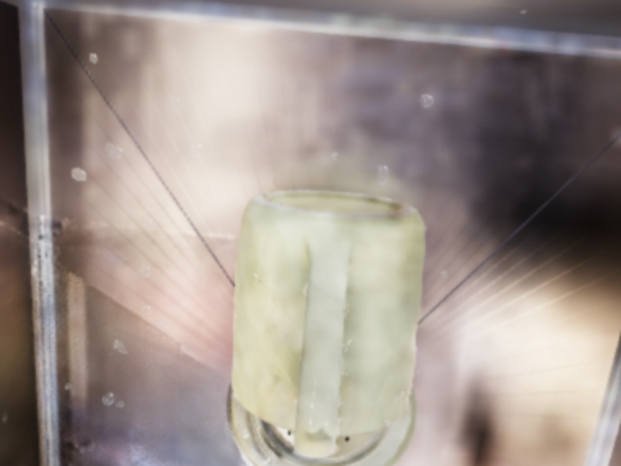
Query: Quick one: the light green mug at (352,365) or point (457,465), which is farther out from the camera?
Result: Point (457,465).
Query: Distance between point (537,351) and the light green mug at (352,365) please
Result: 144 millimetres.
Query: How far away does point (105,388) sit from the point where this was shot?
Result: 288 millimetres.
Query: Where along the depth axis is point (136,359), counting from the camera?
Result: 284 millimetres.
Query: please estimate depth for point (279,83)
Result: 247 millimetres.
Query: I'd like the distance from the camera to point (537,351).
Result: 274 millimetres.
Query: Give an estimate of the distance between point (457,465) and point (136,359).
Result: 208 millimetres.
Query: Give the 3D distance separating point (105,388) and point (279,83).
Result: 209 millimetres.
